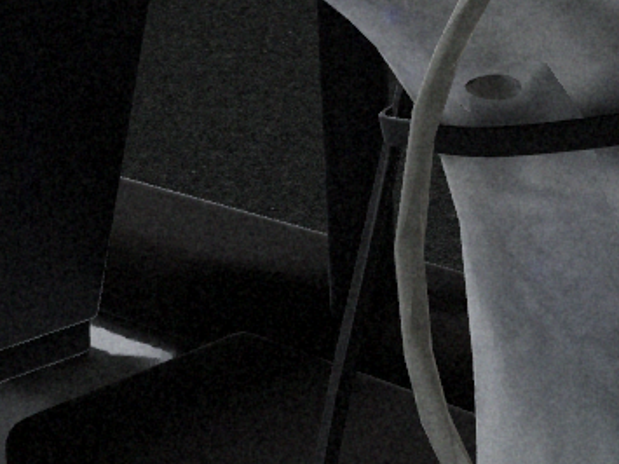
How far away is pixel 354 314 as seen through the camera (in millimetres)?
581

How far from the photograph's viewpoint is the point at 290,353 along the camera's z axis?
106.9 centimetres

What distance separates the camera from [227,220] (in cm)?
117.1

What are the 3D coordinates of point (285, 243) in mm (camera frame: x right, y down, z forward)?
(-10, 5, 1141)

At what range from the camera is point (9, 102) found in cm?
104.7

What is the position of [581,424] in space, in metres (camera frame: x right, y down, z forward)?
(0.057, 0.041, 0.587)

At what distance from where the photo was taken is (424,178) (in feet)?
1.24

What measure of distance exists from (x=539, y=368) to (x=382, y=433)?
410mm

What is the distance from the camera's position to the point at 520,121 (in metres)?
0.55

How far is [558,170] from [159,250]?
59.9cm

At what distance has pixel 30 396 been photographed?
1118 mm

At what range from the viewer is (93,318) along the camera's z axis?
3.923ft

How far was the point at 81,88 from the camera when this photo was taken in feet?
3.52

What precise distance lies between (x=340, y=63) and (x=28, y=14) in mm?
118

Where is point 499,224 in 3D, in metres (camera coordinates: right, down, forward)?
(0.040, -0.002, 0.581)
